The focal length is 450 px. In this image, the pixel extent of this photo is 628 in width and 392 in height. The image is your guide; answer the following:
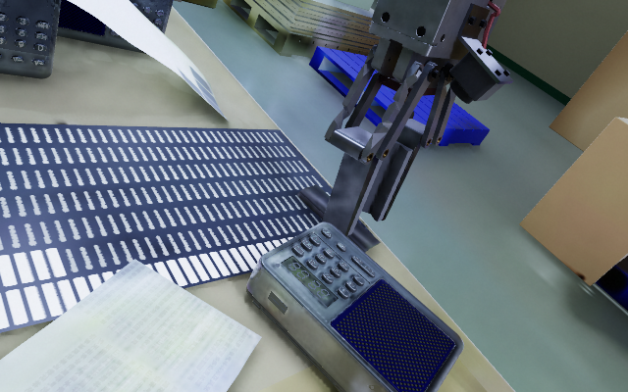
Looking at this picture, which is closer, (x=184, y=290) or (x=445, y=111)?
(x=184, y=290)

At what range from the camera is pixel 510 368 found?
154.8cm

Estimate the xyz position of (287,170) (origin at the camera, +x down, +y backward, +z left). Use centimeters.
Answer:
(-2.2, -37.7, 2.2)

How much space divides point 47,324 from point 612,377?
2.13 meters

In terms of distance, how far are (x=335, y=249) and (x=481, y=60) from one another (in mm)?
134

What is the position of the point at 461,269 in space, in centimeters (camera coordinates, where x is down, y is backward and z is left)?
(31.1, -190.9, -62.0)

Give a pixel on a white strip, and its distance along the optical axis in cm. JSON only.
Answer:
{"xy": [139, 29], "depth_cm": 34.6}

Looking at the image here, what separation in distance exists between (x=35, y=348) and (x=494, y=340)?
1.70 m

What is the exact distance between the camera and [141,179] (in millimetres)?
291

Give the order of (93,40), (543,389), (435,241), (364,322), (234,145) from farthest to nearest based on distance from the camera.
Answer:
(435,241) → (543,389) → (93,40) → (234,145) → (364,322)

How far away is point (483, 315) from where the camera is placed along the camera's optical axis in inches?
67.85

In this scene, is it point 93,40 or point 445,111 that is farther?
point 93,40

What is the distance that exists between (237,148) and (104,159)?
108 mm

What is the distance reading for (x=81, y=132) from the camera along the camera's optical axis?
302 mm

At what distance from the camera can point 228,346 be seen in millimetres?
219

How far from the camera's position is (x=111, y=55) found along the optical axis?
406 mm

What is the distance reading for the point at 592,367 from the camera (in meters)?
1.76

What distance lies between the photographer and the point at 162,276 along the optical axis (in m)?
0.24
